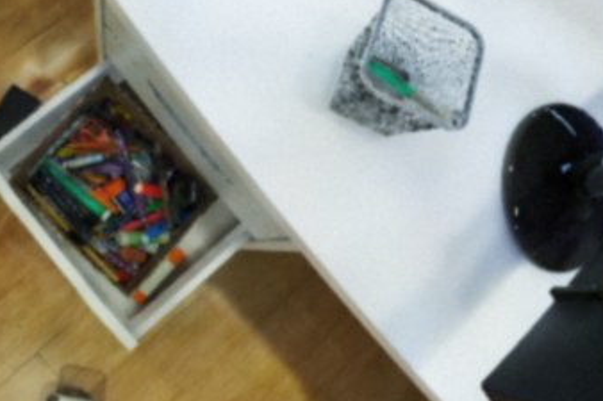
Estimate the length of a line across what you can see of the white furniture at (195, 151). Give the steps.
True size: about 32.0 cm
Edge pixels: (105, 39), (265, 238)
Apparent size = sqrt((265 - 105)^2 + (238 - 39)^2) = 255 px
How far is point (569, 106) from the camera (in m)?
0.600
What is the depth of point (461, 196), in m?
0.532
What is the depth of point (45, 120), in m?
0.658
